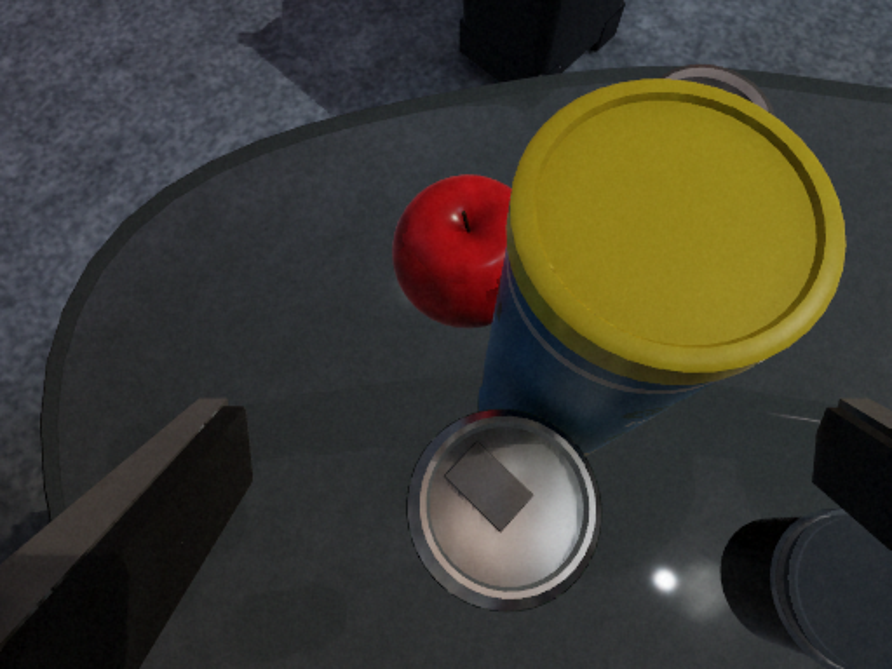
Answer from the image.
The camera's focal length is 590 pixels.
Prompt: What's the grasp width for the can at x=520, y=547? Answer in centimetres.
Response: 5.6 cm

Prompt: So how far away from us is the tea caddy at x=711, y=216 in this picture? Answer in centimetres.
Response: 12.1 cm

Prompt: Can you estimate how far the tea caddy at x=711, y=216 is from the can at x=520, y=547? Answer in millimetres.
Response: 98 mm

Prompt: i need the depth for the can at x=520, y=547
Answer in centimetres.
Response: 16.2 cm

